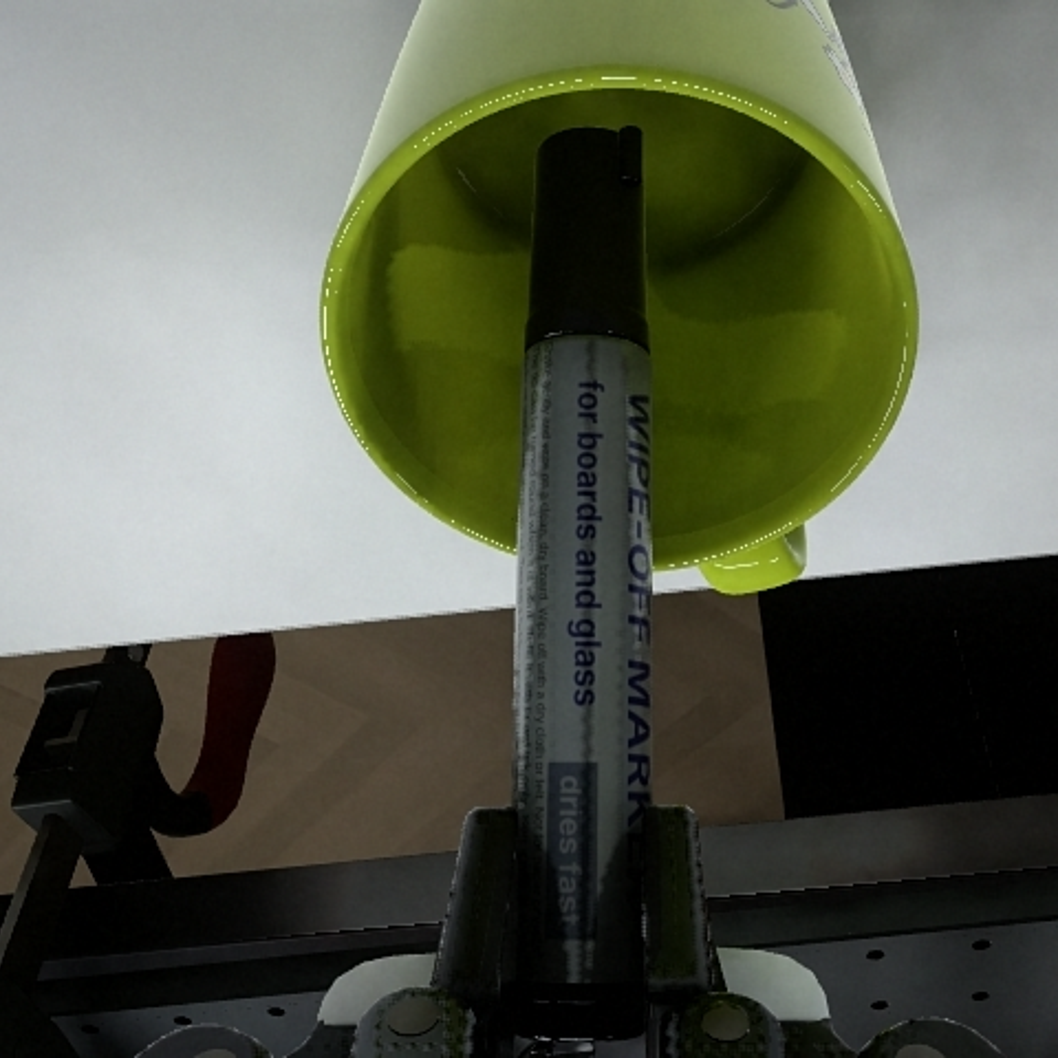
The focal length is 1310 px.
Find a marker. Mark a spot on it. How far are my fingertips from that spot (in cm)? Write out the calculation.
Where the fingertips would meet: pixel (582, 873), depth ≈ 17.4 cm
Marker: pixel (567, 867), depth ≈ 16.1 cm
Forward = object depth − fingertip depth = 16.1 − 17.4 = -1.3 cm
Right of the fingertips ≈ -0.1 cm
Down from the fingertips ≈ -0.4 cm
Distance = √(forward² + right² + down²) = √((-1.3)² + (-0.1)² + (-0.4)²) = 1.4 cm
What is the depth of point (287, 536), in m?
0.338
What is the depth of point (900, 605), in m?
0.553
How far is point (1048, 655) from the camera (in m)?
0.775
